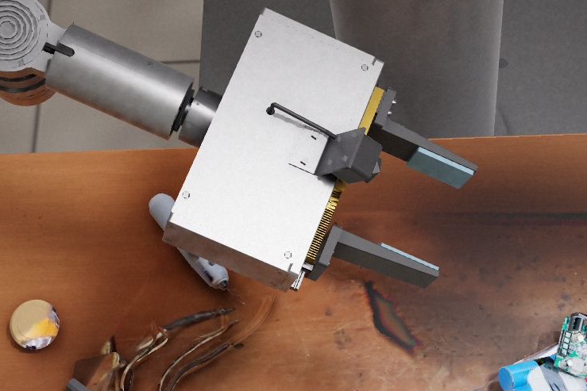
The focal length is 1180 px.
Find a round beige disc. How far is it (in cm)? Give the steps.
Position in the image: (40, 319)
Opposite edges: (9, 324), (59, 324)
Apparent span = 59 − 9 = 50 px
True span ≈ 4.0 cm
Distance from the camera = focal length × true span / apparent span = 1180 × 4.0 / 50 = 94.4 cm
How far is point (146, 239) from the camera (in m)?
0.98
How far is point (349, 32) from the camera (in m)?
1.03
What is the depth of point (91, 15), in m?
1.96
